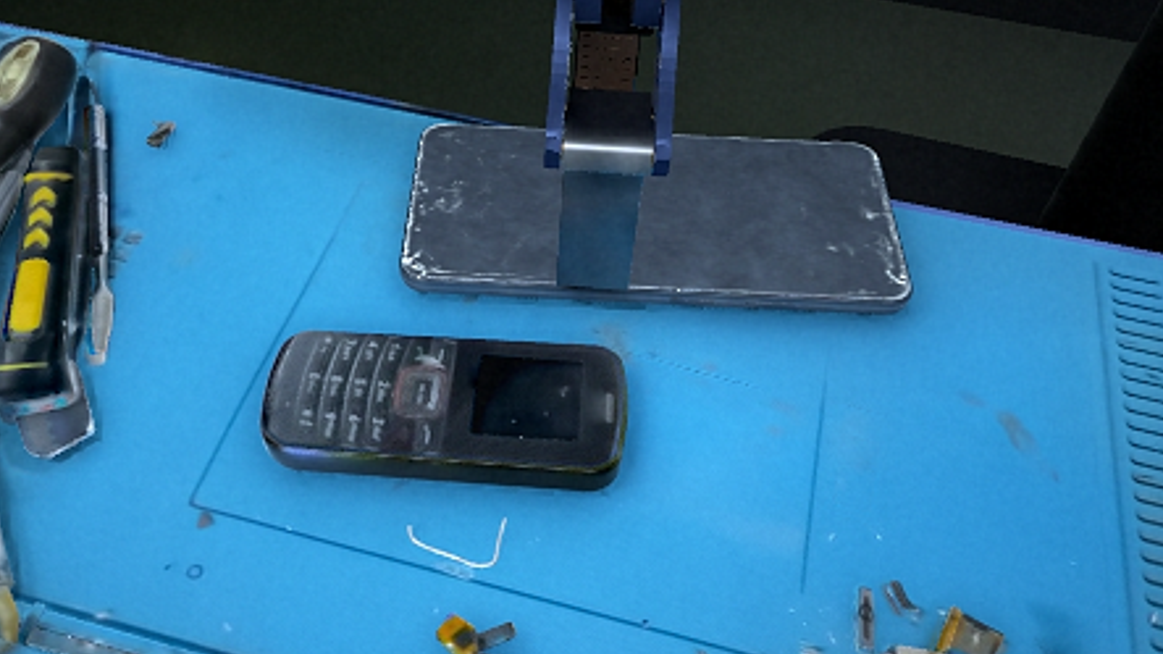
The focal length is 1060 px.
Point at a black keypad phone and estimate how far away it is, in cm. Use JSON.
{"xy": [578, 426], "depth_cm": 29.4}
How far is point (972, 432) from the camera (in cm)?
31.3
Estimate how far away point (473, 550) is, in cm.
28.4
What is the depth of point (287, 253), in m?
0.35
